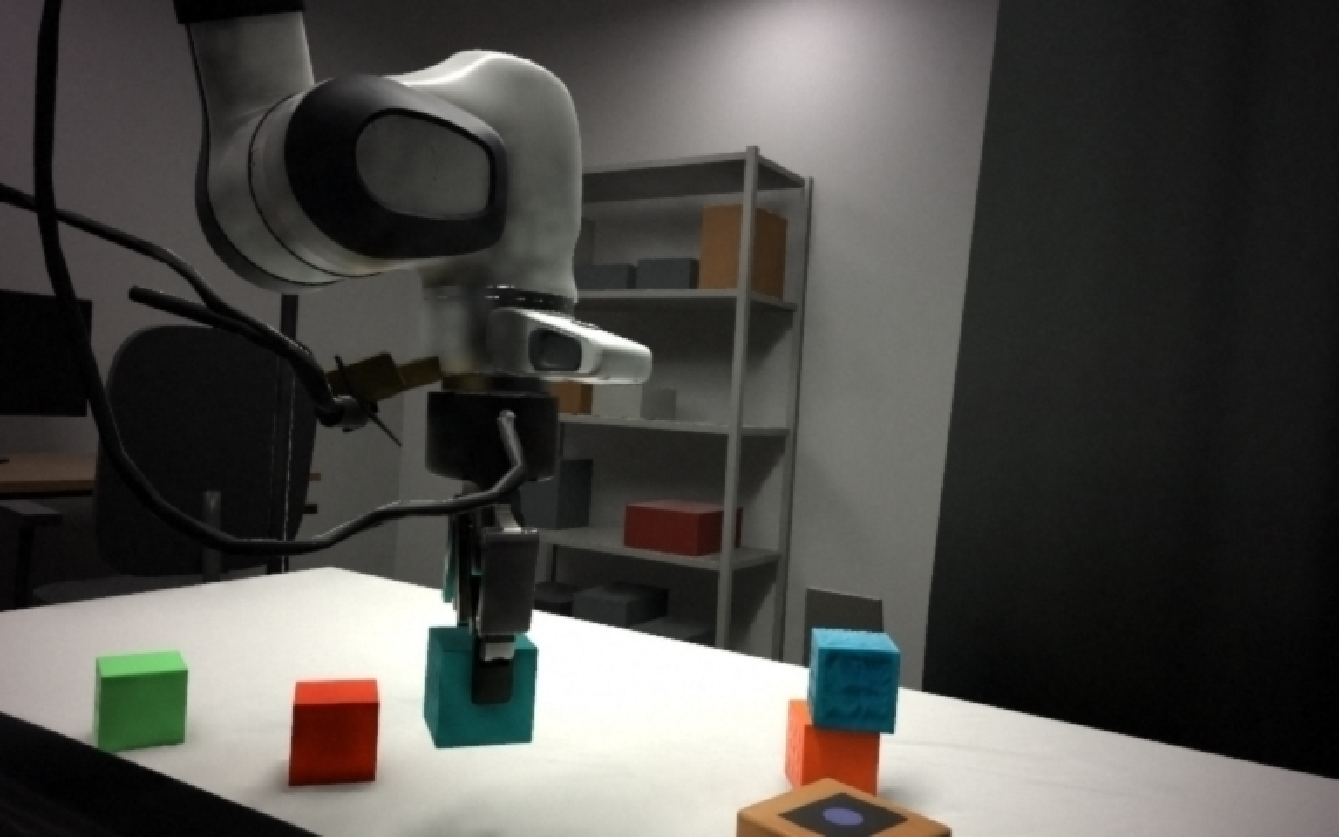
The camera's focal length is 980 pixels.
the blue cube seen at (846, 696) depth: 65.1 cm
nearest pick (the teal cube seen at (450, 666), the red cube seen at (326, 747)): the teal cube
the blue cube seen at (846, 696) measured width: 6.0 cm
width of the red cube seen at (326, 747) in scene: 5.4 cm
